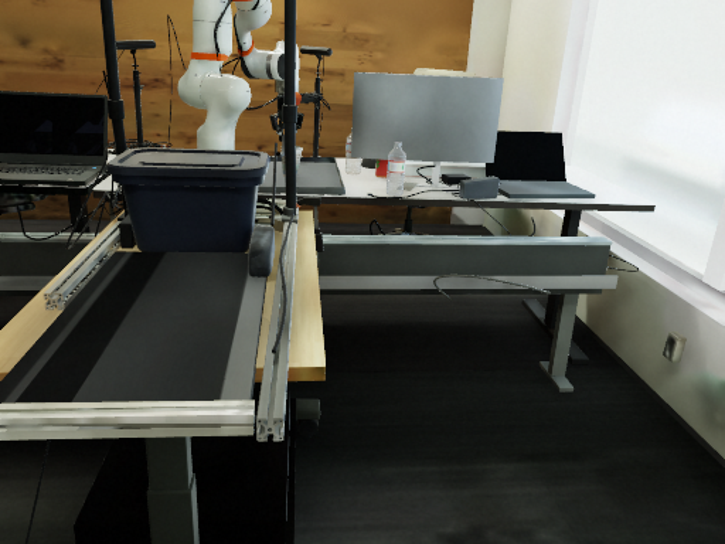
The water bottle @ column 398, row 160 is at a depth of 2.23 m.
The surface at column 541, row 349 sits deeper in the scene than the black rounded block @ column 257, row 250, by 1.39 m.
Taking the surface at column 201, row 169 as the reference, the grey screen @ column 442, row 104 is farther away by 0.86 m.
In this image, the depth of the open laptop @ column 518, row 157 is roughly 2.59 m.
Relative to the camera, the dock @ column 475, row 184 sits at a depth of 2.28 m.
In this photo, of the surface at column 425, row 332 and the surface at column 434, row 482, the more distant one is the surface at column 425, row 332.
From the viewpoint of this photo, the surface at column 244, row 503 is 1.47 m away.
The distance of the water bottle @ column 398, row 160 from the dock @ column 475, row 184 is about 0.30 m.
